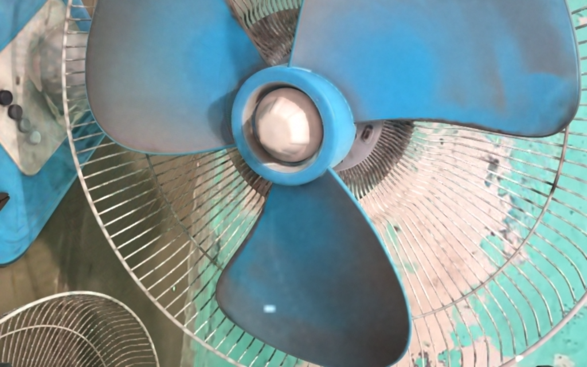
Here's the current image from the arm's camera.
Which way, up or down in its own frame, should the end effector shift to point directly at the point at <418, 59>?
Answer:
In the gripper frame, pointing straight at the point at <418, 59> requires the gripper to move down.
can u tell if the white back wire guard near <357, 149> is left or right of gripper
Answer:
The white back wire guard near <357, 149> is positioned to the gripper's right.
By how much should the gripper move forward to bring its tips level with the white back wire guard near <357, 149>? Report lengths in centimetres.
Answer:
Along the tool axis, the white back wire guard near <357, 149> sits beyond the tool tip by 34.3 centimetres.
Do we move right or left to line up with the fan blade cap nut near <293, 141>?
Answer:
Horizontally, the fan blade cap nut near <293, 141> is offset from the gripper to the right.
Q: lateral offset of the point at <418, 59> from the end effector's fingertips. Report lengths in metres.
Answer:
Measured left/right from the fingertips, the point at <418, 59> sits 0.086 metres right.
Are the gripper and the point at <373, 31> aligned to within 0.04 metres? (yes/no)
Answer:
No.
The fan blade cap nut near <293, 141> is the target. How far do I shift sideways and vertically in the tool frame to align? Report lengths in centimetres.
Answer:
The in-plane displacement from the gripper axis to the fan blade cap nut near <293, 141> amounts to 1.2 centimetres right and 6.9 centimetres down.
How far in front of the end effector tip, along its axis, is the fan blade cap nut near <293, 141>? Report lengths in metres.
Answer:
The gripper's remaining advance to be level with the fan blade cap nut near <293, 141> is 0.292 metres.
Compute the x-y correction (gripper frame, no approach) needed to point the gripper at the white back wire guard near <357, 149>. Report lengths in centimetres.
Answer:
The alignment correction needed for the white back wire guard near <357, 149> in the gripper's frame is 5.9 centimetres right and 9.7 centimetres down.
